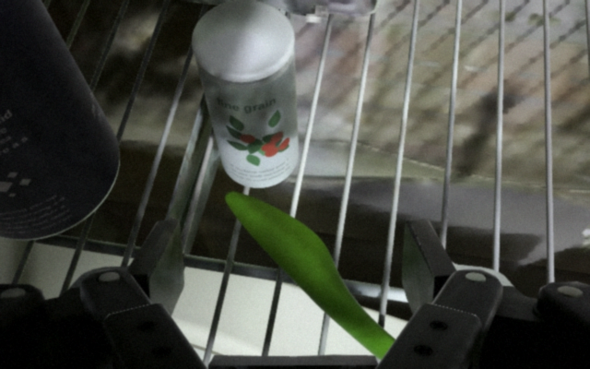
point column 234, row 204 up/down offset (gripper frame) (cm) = 2.8 down
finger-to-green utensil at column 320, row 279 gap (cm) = 9.7
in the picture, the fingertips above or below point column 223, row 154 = below
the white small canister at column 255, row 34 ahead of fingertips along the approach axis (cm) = 8.2
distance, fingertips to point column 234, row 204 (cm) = 12.7
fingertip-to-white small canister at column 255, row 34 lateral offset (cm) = 1.5 to the left
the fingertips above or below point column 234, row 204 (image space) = below
